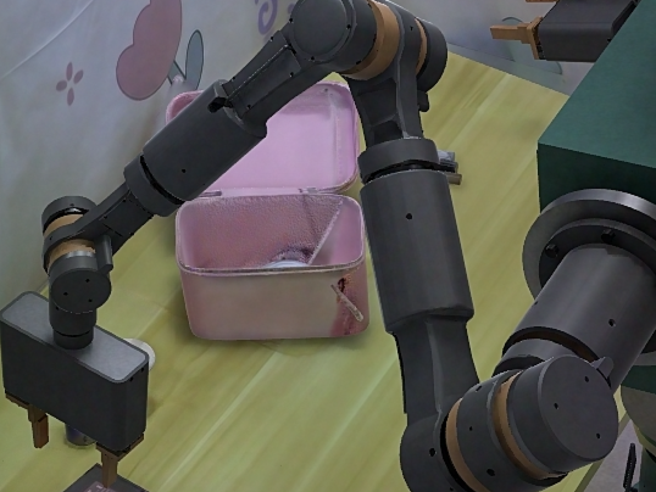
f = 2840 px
Measure how much further back the spot at (x=343, y=278) is relative to the spot at (x=149, y=180). (in metres) A rough figure will do. Tell me briefly.
Looks like 0.4 m.
Measure how much further back the spot at (x=311, y=112) is relative to the spot at (x=400, y=196). (in metres) A rough figure will do. Tell me briefly.
Looks like 0.7 m.
In this picture, how far from the camera is the spot at (x=61, y=306), in metres? A rough figure will do. Tell me briefly.
About 2.4 m from the camera.
does the spot at (x=442, y=387) exceed 1.3 m in distance from the camera
Yep
